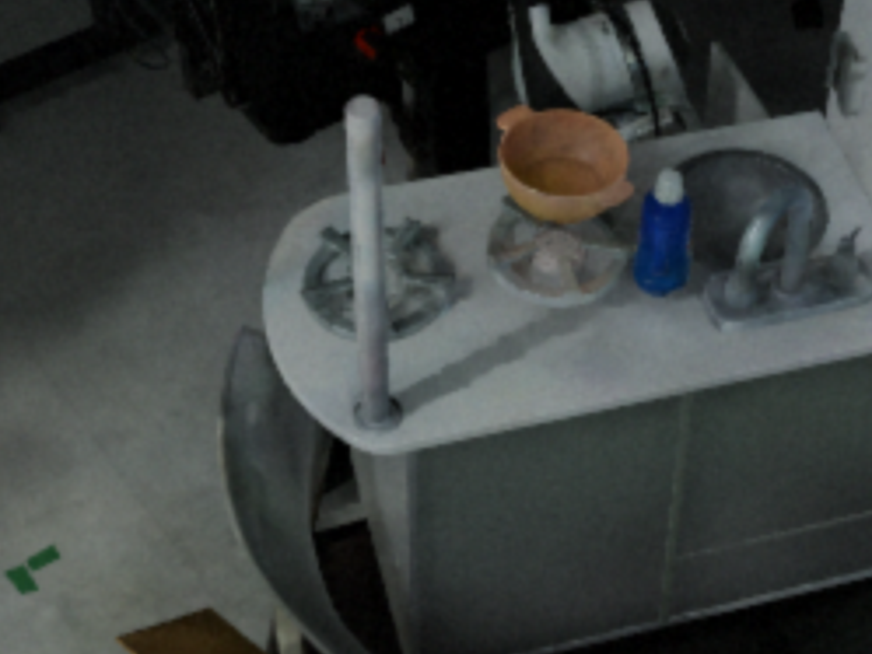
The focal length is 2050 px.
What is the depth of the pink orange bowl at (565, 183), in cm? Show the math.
Actual span ≈ 12.1 cm
Edge pixels: (500, 164), (630, 164)
Span in the image = 630 - 500 = 130 px
Distance = focal length * actual span / span in the image = 2050 * 12.1 / 130 = 190.8 cm
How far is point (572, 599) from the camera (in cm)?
196.5
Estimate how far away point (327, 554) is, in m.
2.163
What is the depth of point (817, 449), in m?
1.923
